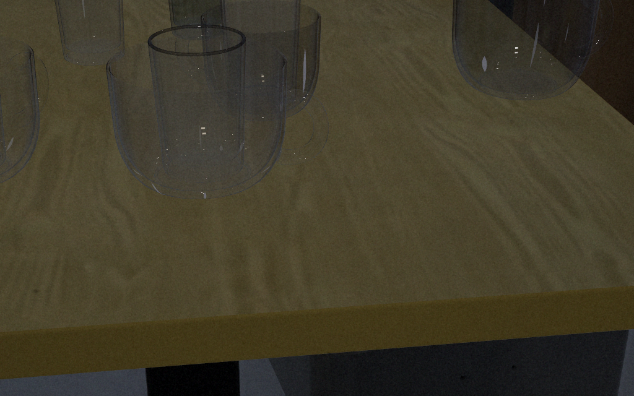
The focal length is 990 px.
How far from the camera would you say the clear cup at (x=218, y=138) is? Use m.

roughly 0.52 metres

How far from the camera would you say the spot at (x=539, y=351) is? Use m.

roughly 1.41 metres

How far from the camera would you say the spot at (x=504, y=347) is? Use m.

roughly 1.39 metres

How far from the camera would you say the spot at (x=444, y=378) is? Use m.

roughly 1.38 metres

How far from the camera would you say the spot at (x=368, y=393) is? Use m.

roughly 1.35 metres

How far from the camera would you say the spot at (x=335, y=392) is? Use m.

roughly 1.34 metres

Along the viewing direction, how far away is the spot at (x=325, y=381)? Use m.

roughly 1.34 metres

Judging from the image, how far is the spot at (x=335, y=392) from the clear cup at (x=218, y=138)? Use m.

roughly 0.87 metres

